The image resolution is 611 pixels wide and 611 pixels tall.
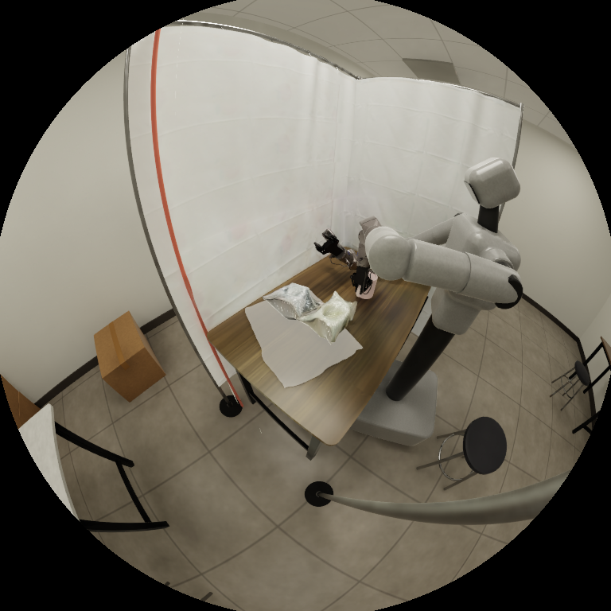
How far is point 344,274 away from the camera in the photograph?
108.9 cm

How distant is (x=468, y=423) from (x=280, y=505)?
1392mm

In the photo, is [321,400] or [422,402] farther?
[422,402]

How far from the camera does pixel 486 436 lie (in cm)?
65.2

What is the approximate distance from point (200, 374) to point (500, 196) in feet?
6.056

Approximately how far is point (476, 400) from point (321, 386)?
5.091 ft

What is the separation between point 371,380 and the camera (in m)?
0.645

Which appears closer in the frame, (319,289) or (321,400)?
(321,400)

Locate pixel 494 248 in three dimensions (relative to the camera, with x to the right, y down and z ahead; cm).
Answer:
(48.1, -14.5, 38.6)

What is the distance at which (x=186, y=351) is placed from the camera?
155.0cm

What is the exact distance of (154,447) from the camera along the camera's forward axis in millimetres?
940

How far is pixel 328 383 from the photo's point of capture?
2.088 ft

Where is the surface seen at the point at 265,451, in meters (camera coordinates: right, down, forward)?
(-0.236, 0.857, 1.051)

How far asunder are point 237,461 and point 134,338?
1.064m

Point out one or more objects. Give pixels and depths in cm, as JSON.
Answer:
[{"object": "crumpled shiny wrapping", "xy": [332, 313], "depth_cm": 75.5}, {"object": "stool", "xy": [483, 457], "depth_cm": 57.6}]

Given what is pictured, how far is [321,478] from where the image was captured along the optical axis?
36.98 inches

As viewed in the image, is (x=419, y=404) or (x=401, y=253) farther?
(x=419, y=404)

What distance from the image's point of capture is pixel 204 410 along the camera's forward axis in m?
1.204
